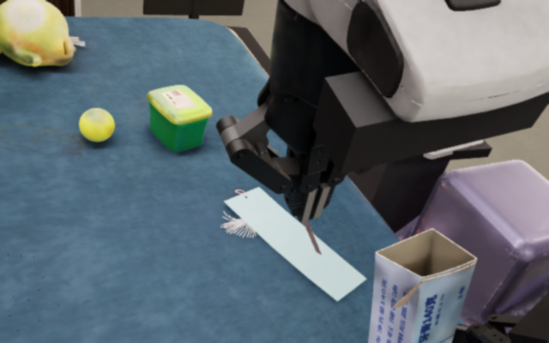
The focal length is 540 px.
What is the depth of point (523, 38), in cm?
17.5
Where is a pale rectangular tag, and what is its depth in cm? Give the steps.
Pixel: (259, 212)
Edge pixels: (230, 199), (344, 296)
Size in pixels = sqrt((344 - 230)^2 + (296 - 199)^2) = 150 px
True size: about 20.8 cm
Depth = focal length * true size / size in pixels = 540 * 20.8 / 150 = 74.9 cm
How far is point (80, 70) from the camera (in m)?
0.957
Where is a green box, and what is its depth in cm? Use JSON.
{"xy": [168, 108], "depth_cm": 79.2}
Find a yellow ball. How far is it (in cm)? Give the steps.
Pixel: (93, 119)
Edge pixels: (78, 124), (114, 124)
Size in pixels = 114 - 78 = 36 px
True size: about 5.0 cm
Depth = focal length * true size / size in pixels = 540 * 5.0 / 36 = 75.0 cm
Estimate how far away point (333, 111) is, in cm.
19.0
